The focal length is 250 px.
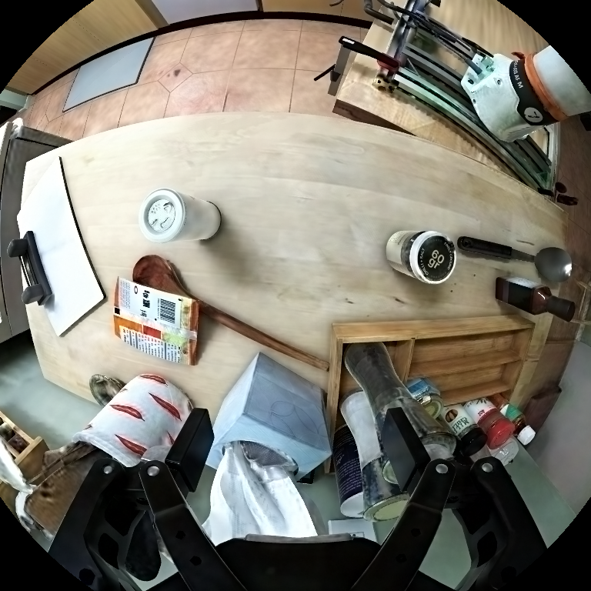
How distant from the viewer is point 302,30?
86.7 centimetres

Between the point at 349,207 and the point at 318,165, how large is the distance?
66mm

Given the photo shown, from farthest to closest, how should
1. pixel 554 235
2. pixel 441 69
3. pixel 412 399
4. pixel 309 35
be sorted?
pixel 309 35 > pixel 554 235 > pixel 441 69 > pixel 412 399

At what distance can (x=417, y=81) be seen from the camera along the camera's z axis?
27.8cm

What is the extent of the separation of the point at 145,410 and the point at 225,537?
0.207 metres

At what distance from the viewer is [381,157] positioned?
27.2 centimetres

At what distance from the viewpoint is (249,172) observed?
278 millimetres

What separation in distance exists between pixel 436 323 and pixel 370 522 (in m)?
0.314

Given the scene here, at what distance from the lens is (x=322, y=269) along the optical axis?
1.011 feet

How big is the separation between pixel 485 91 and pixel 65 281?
812mm

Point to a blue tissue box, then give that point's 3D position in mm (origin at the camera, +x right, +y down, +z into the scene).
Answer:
(268, 432), at (-26, 134, 216)

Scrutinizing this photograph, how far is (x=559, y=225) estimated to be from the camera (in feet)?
0.919

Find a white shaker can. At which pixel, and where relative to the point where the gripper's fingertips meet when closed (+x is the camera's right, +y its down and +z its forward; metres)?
(164, 222), offset (-0.116, -0.125, 0.070)

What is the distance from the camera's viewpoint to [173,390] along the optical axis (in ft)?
1.099

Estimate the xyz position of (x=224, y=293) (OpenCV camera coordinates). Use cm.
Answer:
(-9.4, -0.3, 31.6)

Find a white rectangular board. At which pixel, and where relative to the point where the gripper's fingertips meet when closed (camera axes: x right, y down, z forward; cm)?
[82,290], offset (-36.0, -6.9, 18.7)

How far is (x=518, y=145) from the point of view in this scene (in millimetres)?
317

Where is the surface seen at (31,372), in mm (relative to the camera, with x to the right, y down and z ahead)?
(-728, 214, 372)

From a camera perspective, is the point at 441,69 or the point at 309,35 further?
the point at 309,35

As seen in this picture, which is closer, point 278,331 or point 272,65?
point 278,331
